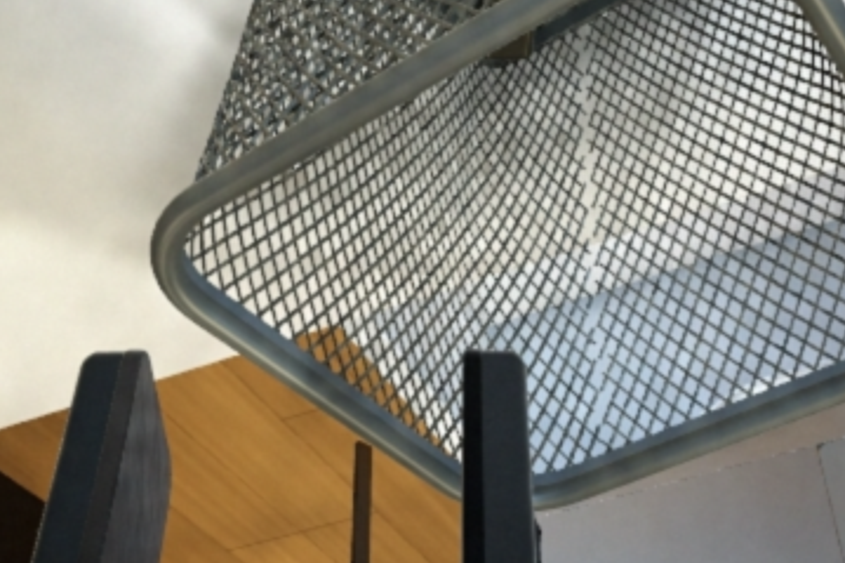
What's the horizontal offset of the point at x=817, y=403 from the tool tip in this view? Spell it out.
Right: seven centimetres
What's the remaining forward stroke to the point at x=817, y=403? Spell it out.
Five centimetres
